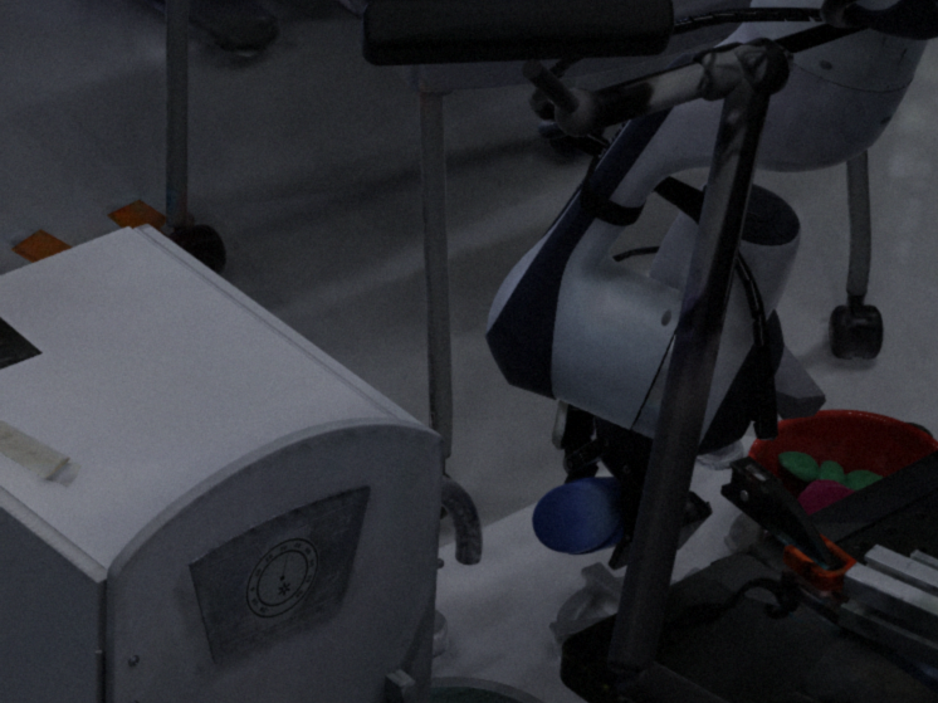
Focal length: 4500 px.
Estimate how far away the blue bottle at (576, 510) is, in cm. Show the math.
Real size ≈ 5.2 cm
Edges: (574, 480), (581, 554)
Apparent size = √((581 − 574)² + (554 − 480)²) = 74 px
Depth = focal length × real size ÷ apparent size = 4500 × 5.2 ÷ 74 = 316.2 cm
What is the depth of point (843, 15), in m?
2.635
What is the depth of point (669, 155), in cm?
281.7
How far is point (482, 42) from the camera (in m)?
2.510
